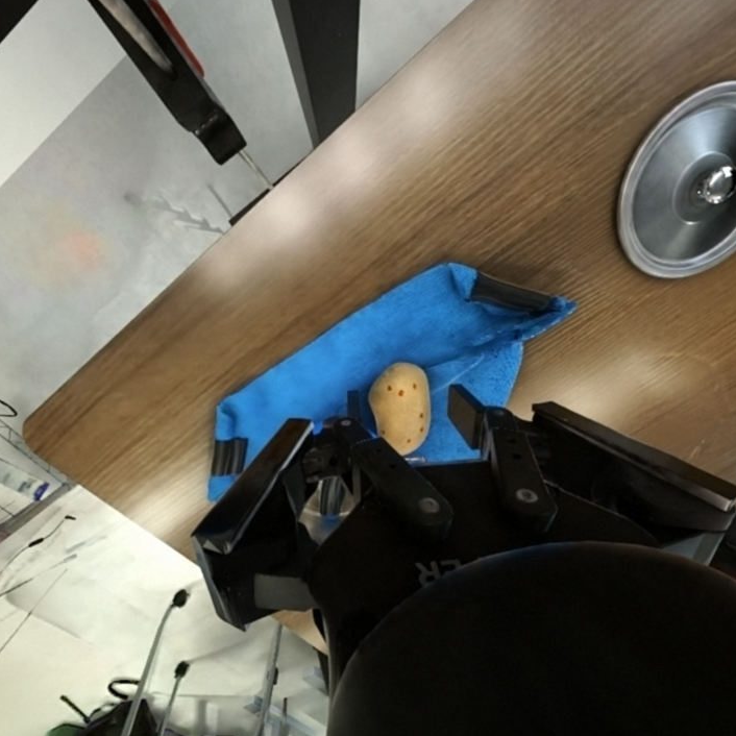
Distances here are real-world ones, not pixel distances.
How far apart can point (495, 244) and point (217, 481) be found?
0.252m

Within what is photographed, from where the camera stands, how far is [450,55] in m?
0.153

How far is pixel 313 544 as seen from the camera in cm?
7.2

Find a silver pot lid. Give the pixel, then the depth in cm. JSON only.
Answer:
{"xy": [691, 190], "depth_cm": 17.7}

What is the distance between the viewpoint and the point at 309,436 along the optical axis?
0.354 feet

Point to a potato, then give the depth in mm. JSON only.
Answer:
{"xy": [406, 401], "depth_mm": 164}

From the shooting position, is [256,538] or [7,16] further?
[7,16]

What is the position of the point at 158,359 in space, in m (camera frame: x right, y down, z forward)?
(-0.139, -0.005, 0.186)

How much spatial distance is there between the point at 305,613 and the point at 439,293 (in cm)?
32.1

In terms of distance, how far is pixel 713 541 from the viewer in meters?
0.073

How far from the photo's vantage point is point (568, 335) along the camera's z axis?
7.99 inches

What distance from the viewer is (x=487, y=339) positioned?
18.0cm

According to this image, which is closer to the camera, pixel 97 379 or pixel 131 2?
pixel 131 2

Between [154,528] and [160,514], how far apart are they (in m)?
0.016

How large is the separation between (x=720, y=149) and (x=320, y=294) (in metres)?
0.243

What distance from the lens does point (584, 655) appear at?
0.089 feet

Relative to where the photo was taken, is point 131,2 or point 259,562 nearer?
point 259,562

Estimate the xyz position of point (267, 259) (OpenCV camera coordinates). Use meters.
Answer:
(-0.061, -0.065, 0.174)

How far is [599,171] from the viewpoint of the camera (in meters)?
0.174
